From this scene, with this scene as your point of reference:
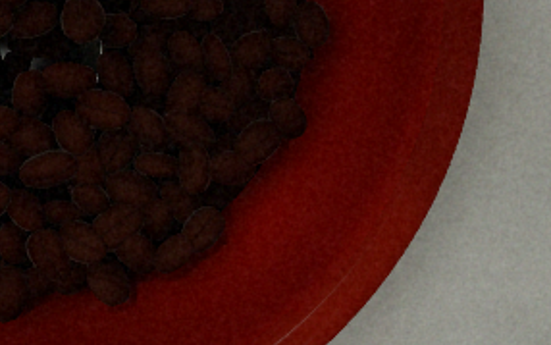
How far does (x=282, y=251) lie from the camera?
0.142m

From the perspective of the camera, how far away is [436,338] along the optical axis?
0.187 meters

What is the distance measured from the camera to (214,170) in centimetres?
14.8

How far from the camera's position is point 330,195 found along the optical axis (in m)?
0.141

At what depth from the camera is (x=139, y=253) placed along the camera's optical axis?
0.485 ft

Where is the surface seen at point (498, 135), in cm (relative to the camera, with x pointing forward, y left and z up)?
(18.8, -5.7, 0.9)

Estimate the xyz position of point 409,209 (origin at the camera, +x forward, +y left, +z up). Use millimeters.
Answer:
(126, -23, -6)

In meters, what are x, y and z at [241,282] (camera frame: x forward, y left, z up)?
(0.142, 0.007, -0.021)

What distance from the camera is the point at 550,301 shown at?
191 mm

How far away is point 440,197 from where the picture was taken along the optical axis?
0.186 metres

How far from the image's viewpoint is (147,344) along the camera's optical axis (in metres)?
0.138

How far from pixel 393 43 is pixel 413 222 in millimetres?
36

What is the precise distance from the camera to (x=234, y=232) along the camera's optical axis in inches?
6.11

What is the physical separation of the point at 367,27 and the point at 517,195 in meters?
0.070

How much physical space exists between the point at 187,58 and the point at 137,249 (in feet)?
0.130
